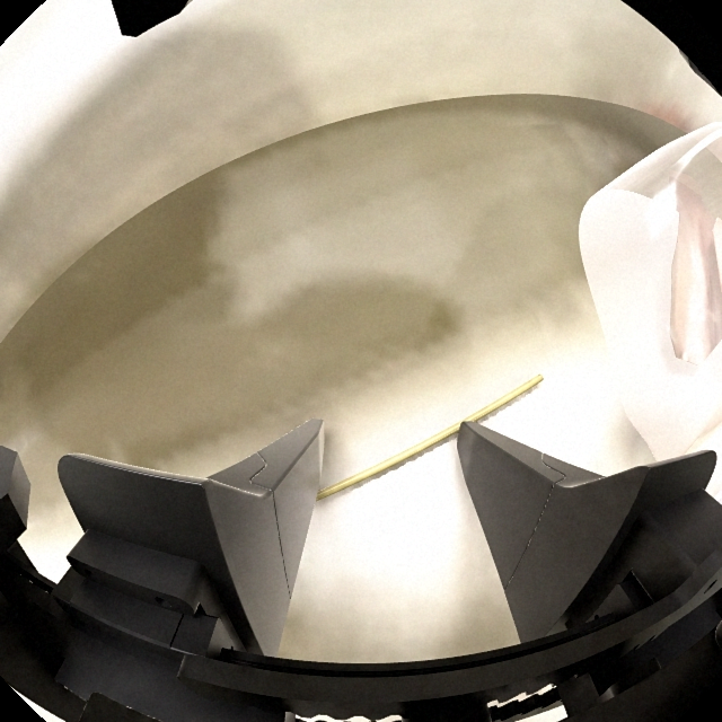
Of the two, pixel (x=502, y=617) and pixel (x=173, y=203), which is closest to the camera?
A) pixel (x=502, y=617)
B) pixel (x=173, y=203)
A
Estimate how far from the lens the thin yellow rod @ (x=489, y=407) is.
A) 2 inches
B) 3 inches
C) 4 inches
C
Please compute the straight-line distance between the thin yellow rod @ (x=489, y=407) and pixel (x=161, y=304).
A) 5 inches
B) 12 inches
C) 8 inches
A
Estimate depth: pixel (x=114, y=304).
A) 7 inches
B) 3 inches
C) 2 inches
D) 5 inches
D
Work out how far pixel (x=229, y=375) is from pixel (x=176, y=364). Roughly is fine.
1 inch
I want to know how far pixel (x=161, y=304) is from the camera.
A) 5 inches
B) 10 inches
A
